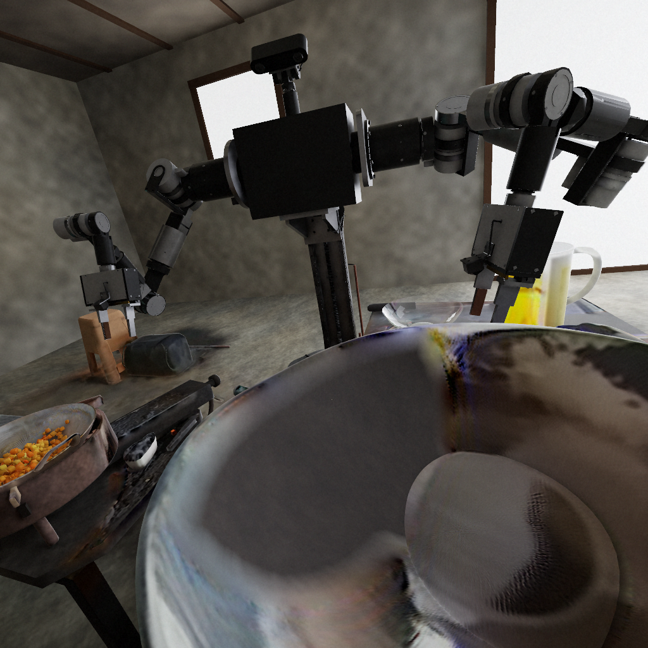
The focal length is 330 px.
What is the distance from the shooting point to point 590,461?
11.74 inches

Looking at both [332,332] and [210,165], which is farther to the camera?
[332,332]

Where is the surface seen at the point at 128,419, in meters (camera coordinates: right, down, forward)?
(-0.512, 0.249, 0.857)

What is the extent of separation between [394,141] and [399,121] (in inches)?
2.37

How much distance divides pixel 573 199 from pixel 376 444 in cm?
63.7

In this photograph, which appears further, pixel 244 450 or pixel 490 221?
pixel 490 221

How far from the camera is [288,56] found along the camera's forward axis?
84.9 centimetres

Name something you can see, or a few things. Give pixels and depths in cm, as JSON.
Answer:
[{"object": "silver wok", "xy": [57, 417], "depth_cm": 76.1}, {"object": "long black slab", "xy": [142, 421], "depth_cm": 84.2}]

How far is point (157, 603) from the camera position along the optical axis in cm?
12.7

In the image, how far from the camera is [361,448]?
1.093ft

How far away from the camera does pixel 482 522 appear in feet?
0.89

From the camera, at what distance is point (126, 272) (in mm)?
835

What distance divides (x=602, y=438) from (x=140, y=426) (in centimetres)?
90.3

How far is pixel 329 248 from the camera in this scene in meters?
1.29

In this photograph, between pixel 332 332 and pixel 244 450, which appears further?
pixel 332 332

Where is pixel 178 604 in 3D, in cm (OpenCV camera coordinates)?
(-6.1, 11.7, 13.7)

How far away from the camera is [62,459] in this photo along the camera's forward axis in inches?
23.87

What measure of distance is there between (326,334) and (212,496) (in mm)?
1191
